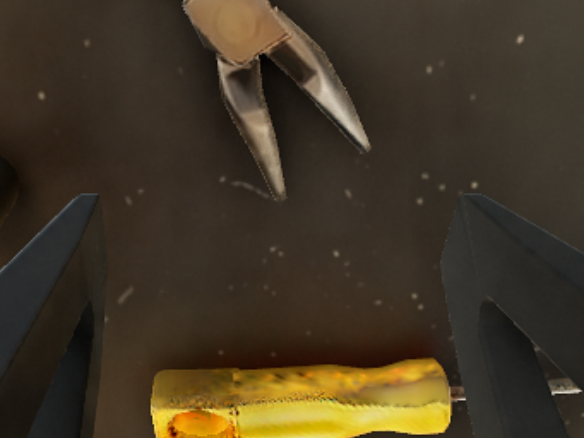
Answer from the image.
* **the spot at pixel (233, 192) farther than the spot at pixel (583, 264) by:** 0.07 m.
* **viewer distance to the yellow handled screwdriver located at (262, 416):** 0.16 m.
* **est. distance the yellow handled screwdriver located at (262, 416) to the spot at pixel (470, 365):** 0.07 m.
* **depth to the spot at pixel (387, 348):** 0.17 m.
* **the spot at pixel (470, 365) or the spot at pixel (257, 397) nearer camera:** The spot at pixel (470, 365).
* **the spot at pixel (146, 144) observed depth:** 0.14 m.
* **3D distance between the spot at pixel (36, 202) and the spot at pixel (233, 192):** 0.04 m.
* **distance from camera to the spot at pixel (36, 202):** 0.14 m.
